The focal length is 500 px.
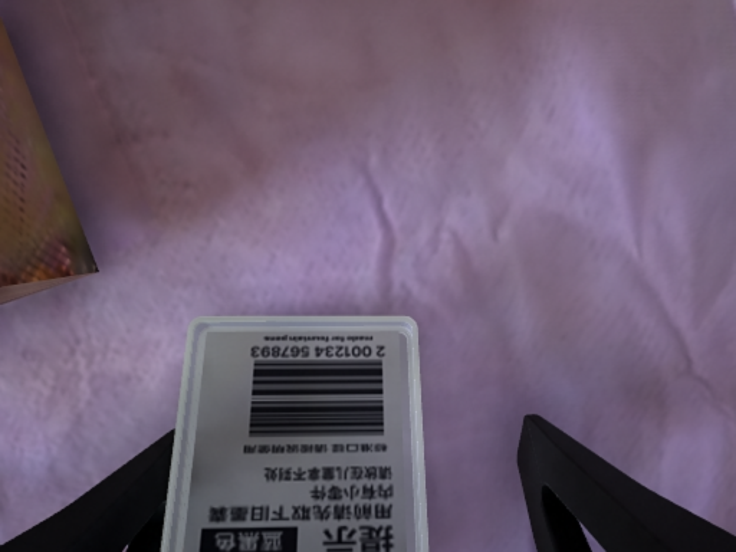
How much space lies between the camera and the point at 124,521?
0.268 feet

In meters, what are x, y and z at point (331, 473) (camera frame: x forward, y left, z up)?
(0.101, 0.007, -0.040)

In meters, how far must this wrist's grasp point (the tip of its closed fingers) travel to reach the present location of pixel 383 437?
0.012

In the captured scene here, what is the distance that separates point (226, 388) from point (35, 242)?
0.046 metres

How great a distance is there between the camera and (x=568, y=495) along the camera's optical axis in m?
0.089

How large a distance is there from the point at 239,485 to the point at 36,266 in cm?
5.7

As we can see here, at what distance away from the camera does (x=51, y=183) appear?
0.347 ft

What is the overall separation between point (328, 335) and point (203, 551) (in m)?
0.048

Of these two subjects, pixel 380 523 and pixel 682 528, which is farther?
pixel 380 523

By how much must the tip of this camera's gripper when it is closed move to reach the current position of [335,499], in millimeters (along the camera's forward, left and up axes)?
(-15, 4, -6)

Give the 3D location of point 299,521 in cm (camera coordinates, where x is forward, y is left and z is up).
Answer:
(9.7, 1.3, -4.8)

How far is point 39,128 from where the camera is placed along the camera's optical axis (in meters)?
0.108

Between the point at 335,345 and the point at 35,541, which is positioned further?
the point at 335,345

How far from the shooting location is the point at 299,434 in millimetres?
103

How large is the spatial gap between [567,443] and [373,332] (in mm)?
45

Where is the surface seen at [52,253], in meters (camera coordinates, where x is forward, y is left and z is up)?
(0.099, 0.063, 0.004)

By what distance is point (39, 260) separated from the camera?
0.309 feet

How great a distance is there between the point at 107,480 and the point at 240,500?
0.025 meters

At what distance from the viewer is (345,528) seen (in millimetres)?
97

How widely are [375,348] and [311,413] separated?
0.020 meters

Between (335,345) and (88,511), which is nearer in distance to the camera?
(88,511)

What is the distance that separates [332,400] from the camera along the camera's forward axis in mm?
106

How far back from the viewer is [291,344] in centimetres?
11.0

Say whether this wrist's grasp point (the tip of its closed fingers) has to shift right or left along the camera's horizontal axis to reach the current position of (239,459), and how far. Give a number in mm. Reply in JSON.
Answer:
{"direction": "left", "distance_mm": 23}
